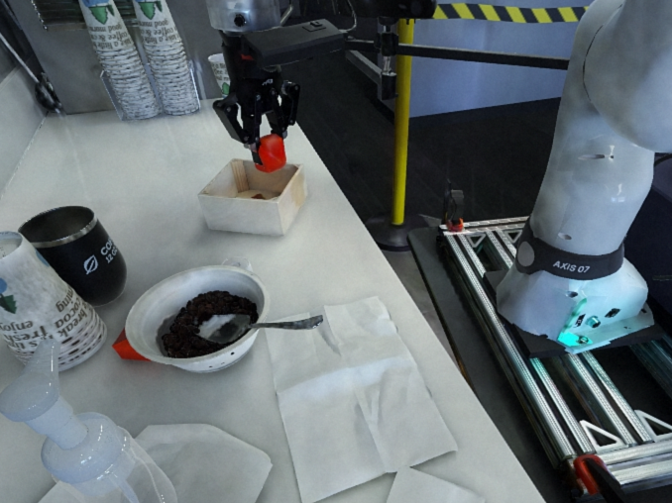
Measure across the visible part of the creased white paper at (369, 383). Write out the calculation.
Actual span ~ 16.0 cm
Edges: (281, 415), (418, 366)
Apparent span = sqrt((418 - 281)**2 + (415 - 366)**2) = 145 px
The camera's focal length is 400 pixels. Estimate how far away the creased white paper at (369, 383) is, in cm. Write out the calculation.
Distance from the camera = focal length * actual span / apparent span = 400 * 16.0 / 145 = 44.1 cm
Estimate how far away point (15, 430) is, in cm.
40.8
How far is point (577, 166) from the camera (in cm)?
43.3
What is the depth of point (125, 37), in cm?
90.4
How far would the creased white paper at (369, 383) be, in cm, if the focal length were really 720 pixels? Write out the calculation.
Distance from the camera = focal length * actual span / apparent span = 720 * 16.0 / 145 = 79.4 cm
